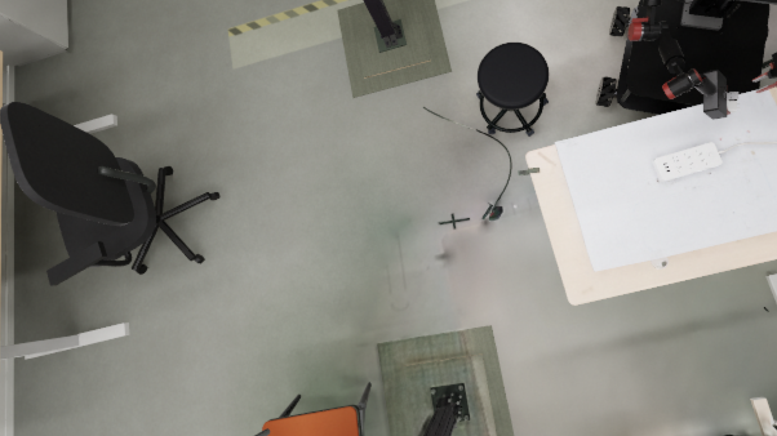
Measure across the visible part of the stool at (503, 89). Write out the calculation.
Real span: about 28.8 cm
Edges: (480, 89), (545, 89)
Span in pixels = 545 - 480 = 65 px
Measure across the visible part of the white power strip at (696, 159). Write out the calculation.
Real span: about 24.0 cm
Edges: (655, 171), (721, 152)
Span in pixels = sqrt((721 - 655)^2 + (171 - 152)^2) = 69 px
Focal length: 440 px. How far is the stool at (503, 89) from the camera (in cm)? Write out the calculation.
Distance from the camera = focal length * real span / span in pixels = 440 * 28.8 / 65 = 195.0 cm
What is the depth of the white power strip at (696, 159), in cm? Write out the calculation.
Distance from the camera = focal length * real span / span in pixels = 440 * 24.0 / 69 = 153.0 cm
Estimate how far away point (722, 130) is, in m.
1.598
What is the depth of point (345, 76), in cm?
260.5
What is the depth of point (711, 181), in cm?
156.9
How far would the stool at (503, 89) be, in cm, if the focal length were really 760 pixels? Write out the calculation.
Distance from the camera = focal length * real span / span in pixels = 760 * 28.8 / 65 = 336.7 cm
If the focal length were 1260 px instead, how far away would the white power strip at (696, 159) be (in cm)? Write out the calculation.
Distance from the camera = focal length * real span / span in pixels = 1260 * 24.0 / 69 = 438.3 cm
